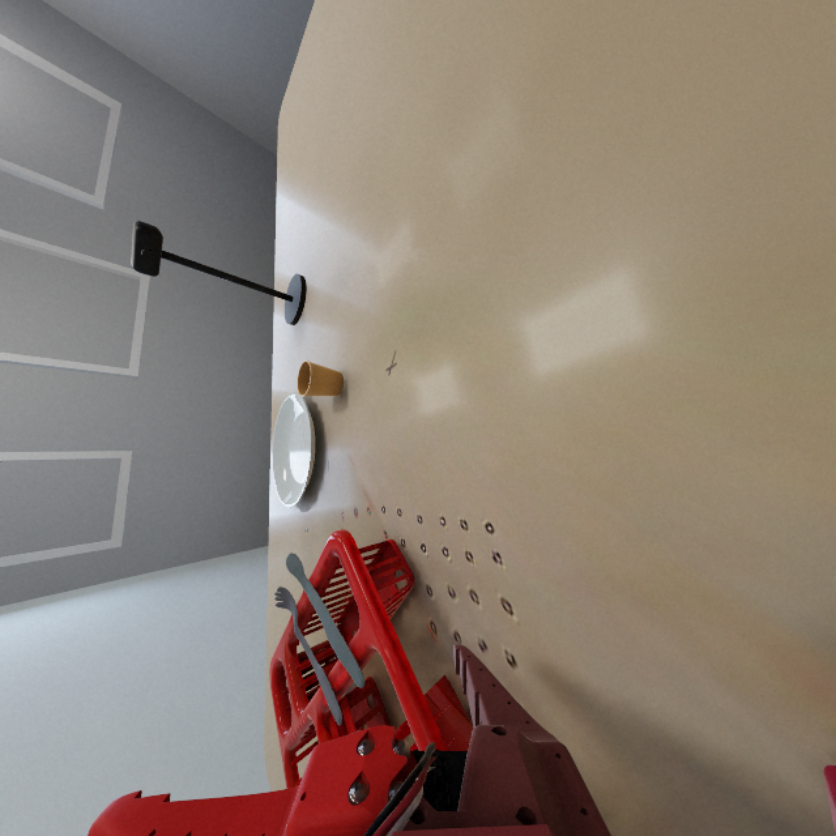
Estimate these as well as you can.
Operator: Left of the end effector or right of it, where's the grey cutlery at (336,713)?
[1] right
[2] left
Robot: [2] left
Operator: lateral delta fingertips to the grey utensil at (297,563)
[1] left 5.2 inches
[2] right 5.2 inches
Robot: [1] left 5.2 inches
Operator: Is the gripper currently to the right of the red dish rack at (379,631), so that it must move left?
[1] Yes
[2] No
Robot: [1] Yes
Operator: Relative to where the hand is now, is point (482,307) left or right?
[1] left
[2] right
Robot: [2] right
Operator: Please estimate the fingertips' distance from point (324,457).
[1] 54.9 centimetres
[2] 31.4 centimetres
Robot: [2] 31.4 centimetres
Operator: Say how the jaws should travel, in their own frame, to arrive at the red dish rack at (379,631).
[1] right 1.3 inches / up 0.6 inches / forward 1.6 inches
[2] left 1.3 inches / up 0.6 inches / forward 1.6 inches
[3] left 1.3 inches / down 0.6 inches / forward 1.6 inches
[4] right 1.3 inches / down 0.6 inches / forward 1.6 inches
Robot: [3] left 1.3 inches / down 0.6 inches / forward 1.6 inches
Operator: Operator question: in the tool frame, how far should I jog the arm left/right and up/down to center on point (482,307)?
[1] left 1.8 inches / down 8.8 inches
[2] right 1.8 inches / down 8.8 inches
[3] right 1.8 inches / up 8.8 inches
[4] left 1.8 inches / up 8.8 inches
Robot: [3] right 1.8 inches / up 8.8 inches
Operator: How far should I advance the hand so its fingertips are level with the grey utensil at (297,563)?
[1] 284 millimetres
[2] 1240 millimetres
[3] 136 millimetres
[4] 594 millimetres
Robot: [3] 136 millimetres
